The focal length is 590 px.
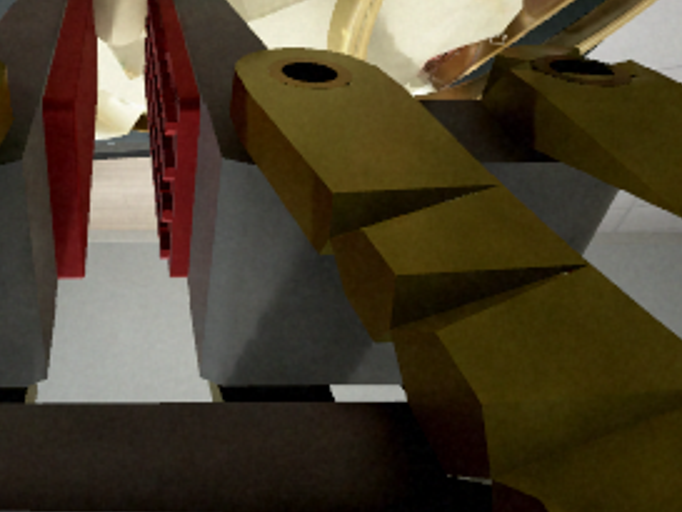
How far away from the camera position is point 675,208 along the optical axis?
0.135 feet

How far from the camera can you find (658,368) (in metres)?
0.026

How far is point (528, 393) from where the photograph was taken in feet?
0.078

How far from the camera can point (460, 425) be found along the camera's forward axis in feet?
0.078

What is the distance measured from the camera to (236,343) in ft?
0.171

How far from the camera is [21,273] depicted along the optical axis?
0.041m

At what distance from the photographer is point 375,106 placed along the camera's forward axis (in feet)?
0.134

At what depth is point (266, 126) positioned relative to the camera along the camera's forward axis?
3.8cm

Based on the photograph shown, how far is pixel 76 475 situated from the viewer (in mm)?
21
